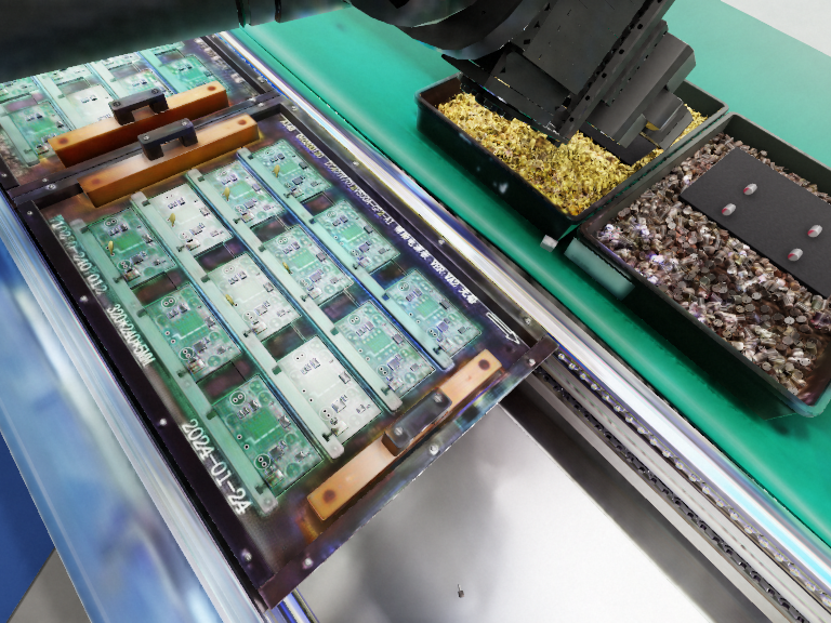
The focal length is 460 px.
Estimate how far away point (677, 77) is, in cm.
25.2
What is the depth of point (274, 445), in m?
0.26
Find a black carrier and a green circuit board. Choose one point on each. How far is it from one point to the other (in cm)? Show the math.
Black carrier: pixel (424, 414), depth ≈ 24.5 cm
Green circuit board: pixel (174, 316), depth ≈ 29.7 cm
Offset across the image ≈ 16.7 cm
Depth offset = 29.7 − 24.5 = 5.2 cm
Straight-line distance = √(offset across the image² + depth offset²) = √(16.7² + 5.2²) = 17.5 cm
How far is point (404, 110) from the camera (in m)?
0.43
